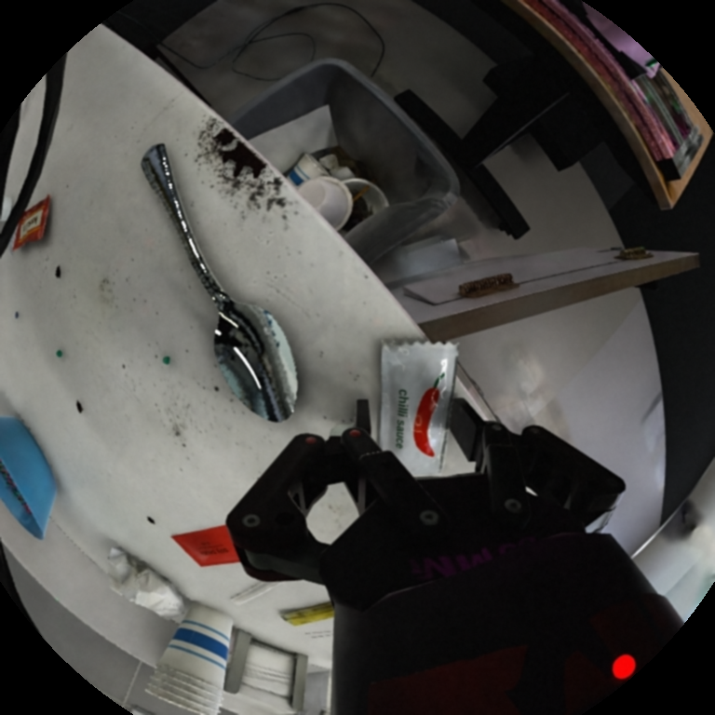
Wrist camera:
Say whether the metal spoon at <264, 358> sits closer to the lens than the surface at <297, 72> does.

Yes

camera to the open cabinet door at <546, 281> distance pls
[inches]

8.6

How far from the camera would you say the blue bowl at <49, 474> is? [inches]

7.2

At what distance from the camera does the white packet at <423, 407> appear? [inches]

6.2

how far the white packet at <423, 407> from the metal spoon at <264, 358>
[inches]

3.6

